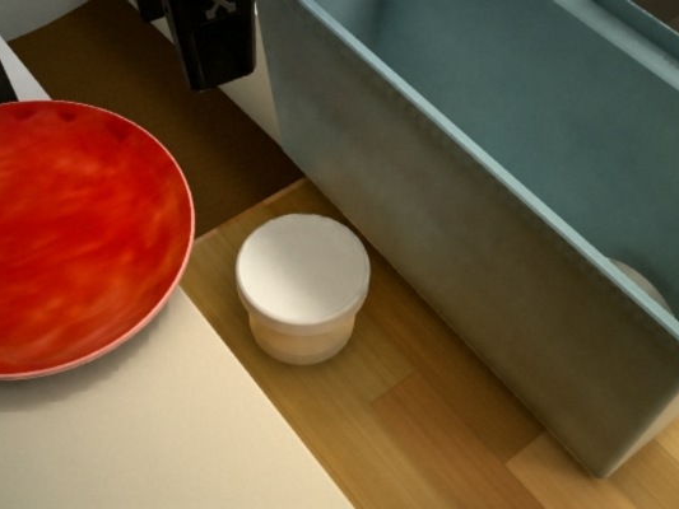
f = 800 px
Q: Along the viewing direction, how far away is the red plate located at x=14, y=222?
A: 23.4 cm
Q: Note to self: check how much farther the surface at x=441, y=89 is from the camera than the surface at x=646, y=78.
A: 9.6 cm
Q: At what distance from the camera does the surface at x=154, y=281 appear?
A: 21.8 cm
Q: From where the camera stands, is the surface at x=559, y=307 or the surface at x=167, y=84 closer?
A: the surface at x=559, y=307
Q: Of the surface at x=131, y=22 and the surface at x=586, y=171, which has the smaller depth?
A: the surface at x=586, y=171
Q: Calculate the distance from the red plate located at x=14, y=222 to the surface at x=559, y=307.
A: 18.2 cm
